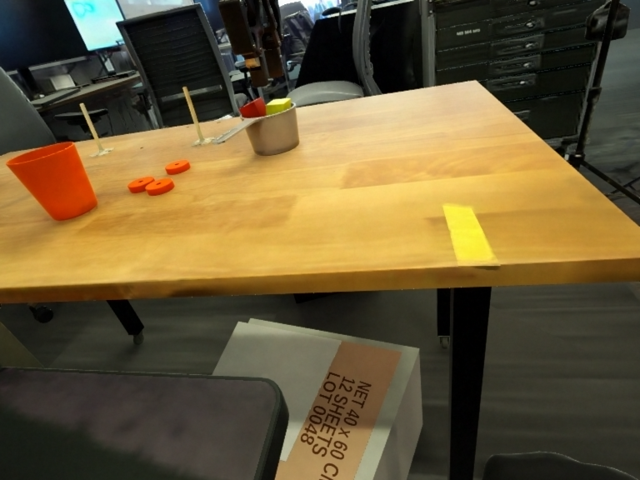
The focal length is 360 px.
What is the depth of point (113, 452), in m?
0.151
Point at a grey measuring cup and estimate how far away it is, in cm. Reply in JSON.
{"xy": [262, 138], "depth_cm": 52.9}
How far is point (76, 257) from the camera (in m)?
0.377
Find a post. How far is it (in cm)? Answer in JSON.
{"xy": [194, 117], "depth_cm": 67.0}
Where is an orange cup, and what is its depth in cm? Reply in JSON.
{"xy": [72, 186], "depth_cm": 45.7}
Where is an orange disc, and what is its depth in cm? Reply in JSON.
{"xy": [166, 185], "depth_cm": 48.9}
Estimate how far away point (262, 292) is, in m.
0.299
